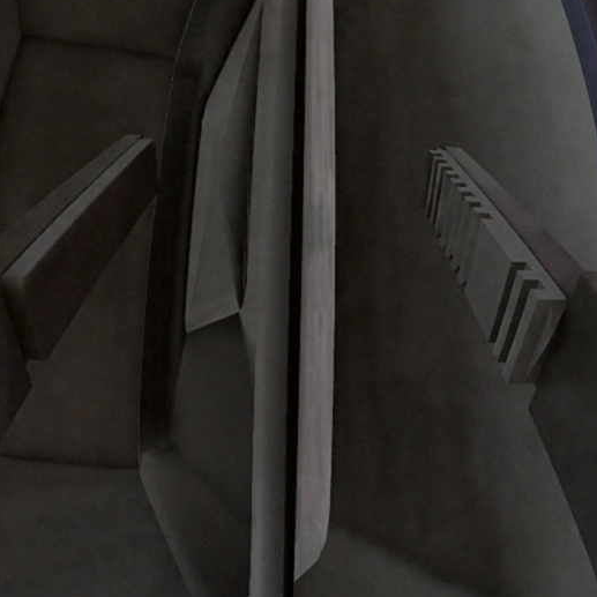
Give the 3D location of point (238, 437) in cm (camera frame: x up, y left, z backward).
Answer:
(-4.2, 1.8, -14.7)

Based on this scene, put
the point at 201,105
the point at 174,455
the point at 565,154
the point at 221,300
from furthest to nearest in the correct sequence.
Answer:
the point at 201,105
the point at 174,455
the point at 221,300
the point at 565,154

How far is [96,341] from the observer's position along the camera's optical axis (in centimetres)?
31.3

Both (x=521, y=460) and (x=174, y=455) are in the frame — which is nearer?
(x=521, y=460)

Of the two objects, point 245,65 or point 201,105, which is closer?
point 245,65

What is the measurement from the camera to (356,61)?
0.768ft

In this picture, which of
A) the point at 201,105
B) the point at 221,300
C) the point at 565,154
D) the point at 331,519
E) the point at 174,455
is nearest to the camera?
the point at 565,154

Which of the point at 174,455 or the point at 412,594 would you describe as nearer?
the point at 412,594

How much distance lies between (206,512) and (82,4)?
1.071 feet

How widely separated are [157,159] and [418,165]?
0.749ft

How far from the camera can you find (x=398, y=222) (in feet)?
0.622

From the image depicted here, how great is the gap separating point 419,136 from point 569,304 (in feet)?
0.480

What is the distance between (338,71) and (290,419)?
23.2cm

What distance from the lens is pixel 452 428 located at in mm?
151

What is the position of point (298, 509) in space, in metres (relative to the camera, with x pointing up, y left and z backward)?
(-0.039, 0.000, -0.087)

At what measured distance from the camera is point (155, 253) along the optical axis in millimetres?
309

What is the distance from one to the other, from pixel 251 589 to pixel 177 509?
0.098m

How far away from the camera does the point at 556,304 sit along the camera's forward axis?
1.88 inches

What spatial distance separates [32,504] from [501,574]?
0.192 metres

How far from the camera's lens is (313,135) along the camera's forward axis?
0.325 feet

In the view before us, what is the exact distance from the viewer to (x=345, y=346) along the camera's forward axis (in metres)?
0.223

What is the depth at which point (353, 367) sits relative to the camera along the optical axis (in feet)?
0.704

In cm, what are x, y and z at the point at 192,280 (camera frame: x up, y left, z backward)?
(0.9, 5.2, -24.0)
